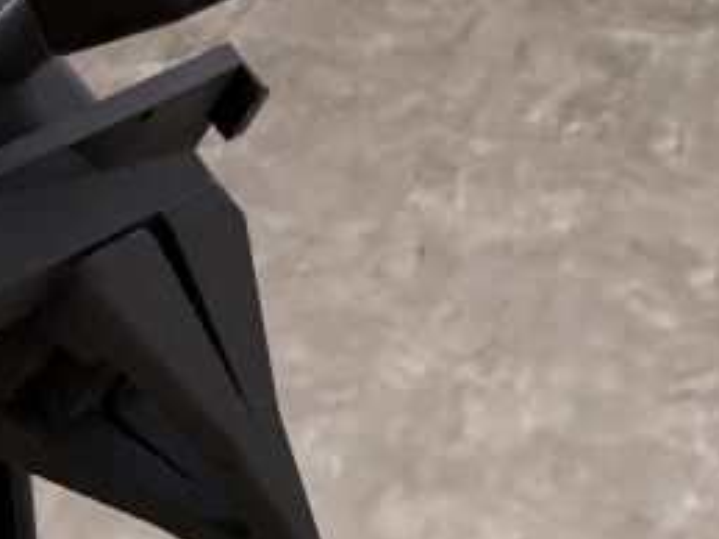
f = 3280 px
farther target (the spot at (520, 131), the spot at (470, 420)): the spot at (520, 131)
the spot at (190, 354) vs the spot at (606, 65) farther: the spot at (606, 65)
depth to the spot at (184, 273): 66 centimeters
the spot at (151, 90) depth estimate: 67 centimeters
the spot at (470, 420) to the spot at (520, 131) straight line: 41 centimeters
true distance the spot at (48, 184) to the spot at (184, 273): 3 centimeters
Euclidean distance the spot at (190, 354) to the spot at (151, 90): 6 centimeters
